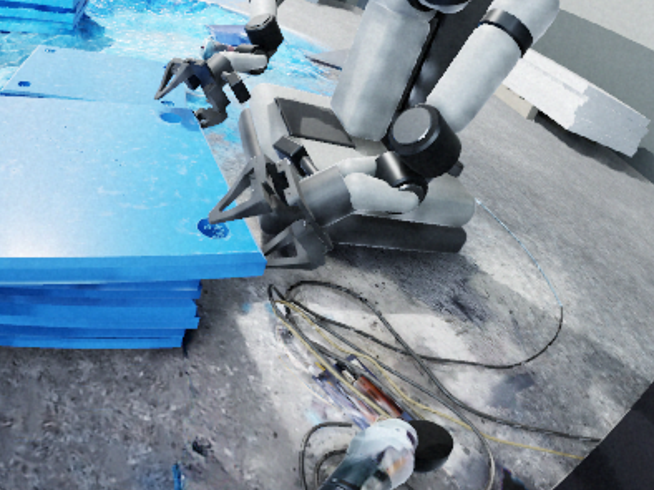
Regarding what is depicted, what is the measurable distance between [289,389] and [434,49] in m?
0.73

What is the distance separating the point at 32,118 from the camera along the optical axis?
0.55m

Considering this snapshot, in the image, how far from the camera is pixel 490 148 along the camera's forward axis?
208.8 centimetres

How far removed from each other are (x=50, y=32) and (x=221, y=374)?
1467 mm

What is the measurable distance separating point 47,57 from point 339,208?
3.725ft

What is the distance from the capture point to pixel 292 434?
59.9 centimetres

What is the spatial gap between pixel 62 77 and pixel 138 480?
1.01 meters

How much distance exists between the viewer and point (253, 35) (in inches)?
30.40

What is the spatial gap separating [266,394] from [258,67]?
0.56 m

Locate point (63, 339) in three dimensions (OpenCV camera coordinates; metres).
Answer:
(-0.348, 0.134, 0.529)

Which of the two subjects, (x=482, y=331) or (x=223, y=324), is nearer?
(x=223, y=324)

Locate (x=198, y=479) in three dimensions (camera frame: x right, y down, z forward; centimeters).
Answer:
(-15.7, 29.3, 49.9)

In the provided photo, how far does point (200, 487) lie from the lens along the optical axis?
49.1 centimetres

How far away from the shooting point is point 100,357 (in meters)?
0.58

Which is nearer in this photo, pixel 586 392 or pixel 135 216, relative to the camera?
pixel 135 216

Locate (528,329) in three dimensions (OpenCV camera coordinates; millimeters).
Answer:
(475, 209, 996)

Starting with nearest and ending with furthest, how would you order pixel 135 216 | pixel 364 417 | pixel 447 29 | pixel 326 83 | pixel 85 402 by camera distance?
1. pixel 135 216
2. pixel 85 402
3. pixel 364 417
4. pixel 447 29
5. pixel 326 83

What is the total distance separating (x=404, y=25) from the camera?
800 millimetres

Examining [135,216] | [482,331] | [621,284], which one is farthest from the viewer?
[621,284]

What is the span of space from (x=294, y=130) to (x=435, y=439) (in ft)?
2.07

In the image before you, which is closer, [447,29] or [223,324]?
[223,324]

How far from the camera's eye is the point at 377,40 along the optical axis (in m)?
0.84

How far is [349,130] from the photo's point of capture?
938 millimetres
